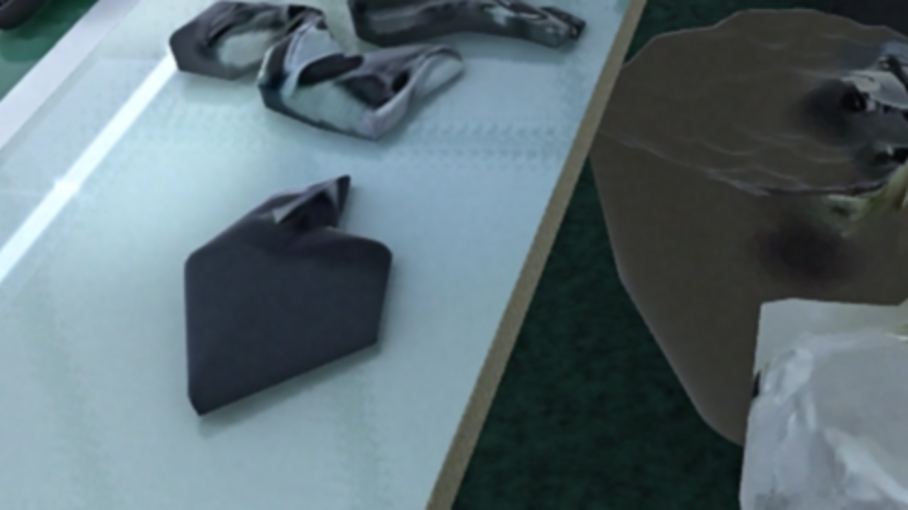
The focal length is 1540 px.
Operator: What depth would a depth sensor at the camera report for the dark grey angular scrap at (332, 293)? Use a full sentence.
Robot: The dark grey angular scrap at (332, 293) has a depth from the camera of 104.6 centimetres.
Operator: Any idea how wide the dark grey angular scrap at (332, 293) is? Use a full sentence.
Robot: The width across the dark grey angular scrap at (332, 293) works out to 15.7 centimetres.
